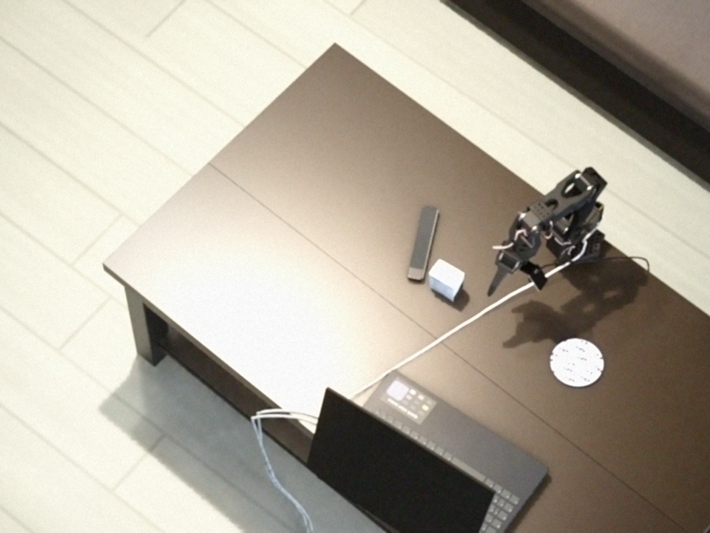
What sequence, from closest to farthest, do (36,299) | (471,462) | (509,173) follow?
(471,462) < (509,173) < (36,299)

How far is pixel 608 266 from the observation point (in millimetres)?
4687

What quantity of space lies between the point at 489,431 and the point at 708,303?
0.817 meters

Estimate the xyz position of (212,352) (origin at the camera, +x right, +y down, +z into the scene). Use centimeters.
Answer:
(-27.5, 16.5, 460.4)

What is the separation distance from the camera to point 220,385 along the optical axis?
4913 mm

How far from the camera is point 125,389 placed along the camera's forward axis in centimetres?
501.0

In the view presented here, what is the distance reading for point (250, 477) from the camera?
4911mm

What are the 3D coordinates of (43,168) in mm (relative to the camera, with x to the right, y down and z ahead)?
(-689, -217, 5271)

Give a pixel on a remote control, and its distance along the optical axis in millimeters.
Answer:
(424,240), 4703 millimeters

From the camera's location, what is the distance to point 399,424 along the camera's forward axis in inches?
177.29

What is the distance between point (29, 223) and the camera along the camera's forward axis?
5204 millimetres

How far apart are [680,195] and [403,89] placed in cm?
66.3

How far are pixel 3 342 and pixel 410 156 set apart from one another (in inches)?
38.31

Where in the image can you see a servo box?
[439, 278]

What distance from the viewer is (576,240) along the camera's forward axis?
4.644m

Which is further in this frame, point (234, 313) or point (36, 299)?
point (36, 299)

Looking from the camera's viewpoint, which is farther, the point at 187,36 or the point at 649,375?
the point at 187,36

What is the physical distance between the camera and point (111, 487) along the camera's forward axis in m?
4.903

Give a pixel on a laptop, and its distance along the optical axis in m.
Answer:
(388, 452), 4.284 m

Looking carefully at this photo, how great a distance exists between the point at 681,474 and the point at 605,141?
105.7 cm
